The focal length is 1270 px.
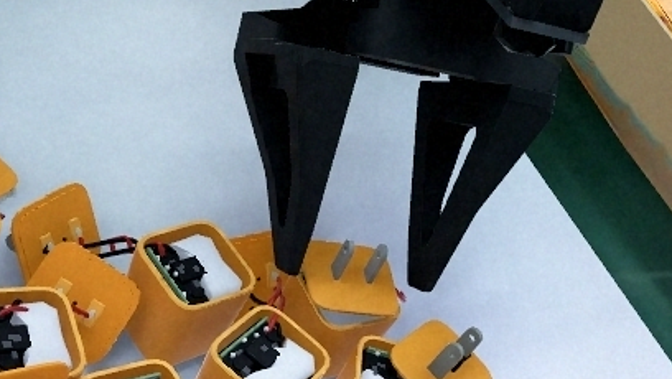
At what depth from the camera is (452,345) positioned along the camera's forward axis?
1.363ft

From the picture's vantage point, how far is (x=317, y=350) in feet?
1.375

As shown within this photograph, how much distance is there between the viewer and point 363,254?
44.5 centimetres

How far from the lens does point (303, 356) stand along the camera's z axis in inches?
16.35

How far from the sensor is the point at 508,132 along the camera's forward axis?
0.416m

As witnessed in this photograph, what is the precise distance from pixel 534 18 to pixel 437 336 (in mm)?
140

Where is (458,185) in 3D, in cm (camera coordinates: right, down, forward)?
(4.1, -0.1, 42.8)

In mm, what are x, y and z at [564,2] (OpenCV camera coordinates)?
(61, -50, 336)

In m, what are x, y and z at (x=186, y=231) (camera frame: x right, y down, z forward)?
(-0.050, 0.014, 0.436)

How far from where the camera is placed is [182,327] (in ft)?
1.365

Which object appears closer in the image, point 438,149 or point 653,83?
point 438,149

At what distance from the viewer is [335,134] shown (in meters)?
0.397

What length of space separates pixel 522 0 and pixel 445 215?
116 mm

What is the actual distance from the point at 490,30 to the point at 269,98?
79mm

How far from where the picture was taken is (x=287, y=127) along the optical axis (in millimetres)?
434

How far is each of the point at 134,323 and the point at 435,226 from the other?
10.6cm

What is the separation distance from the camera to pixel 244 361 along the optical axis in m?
0.406

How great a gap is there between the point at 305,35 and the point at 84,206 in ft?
0.332

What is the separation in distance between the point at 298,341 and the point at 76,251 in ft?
0.254
